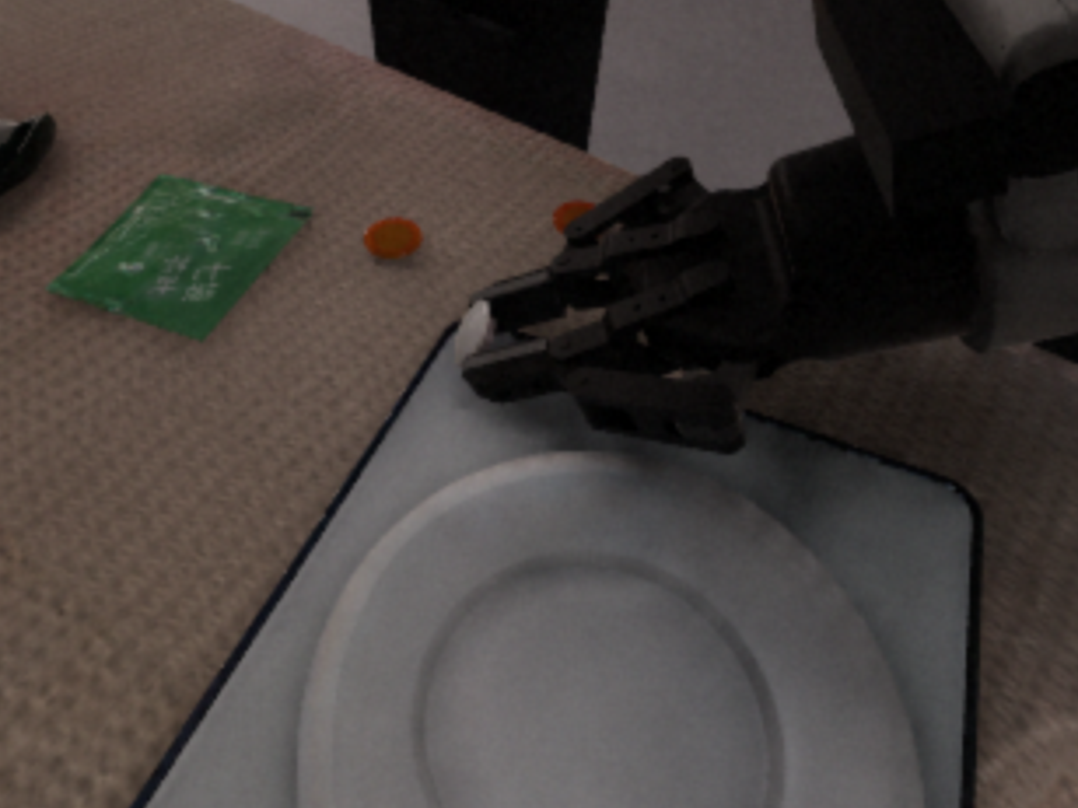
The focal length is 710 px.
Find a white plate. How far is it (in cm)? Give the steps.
Pixel: (642, 799)
Opposite edges: (298, 752), (916, 752)
Span in the image = 916 - 298 = 618 px
Real span: about 17.9 cm
Distance from the camera = focal length * real span / span in the image = 710 * 17.9 / 618 = 20.6 cm
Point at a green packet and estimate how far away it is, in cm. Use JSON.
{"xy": [155, 274], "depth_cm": 34.3}
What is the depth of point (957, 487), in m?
0.28
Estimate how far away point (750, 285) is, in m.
0.24
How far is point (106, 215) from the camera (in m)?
0.38
